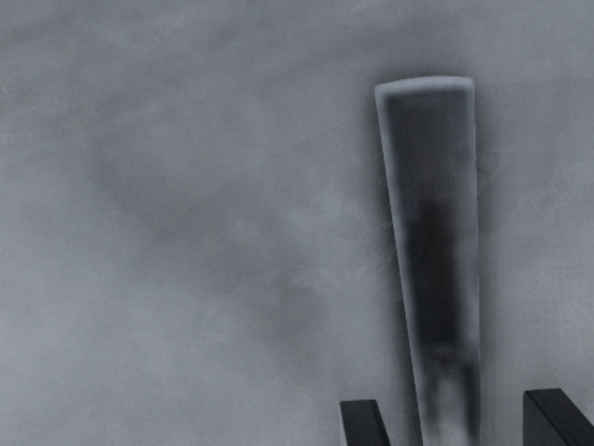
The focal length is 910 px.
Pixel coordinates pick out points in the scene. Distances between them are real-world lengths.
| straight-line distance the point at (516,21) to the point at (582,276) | 54 millimeters |
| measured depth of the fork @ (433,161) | 179 millimeters |
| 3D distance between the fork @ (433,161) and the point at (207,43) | 49 millimeters |
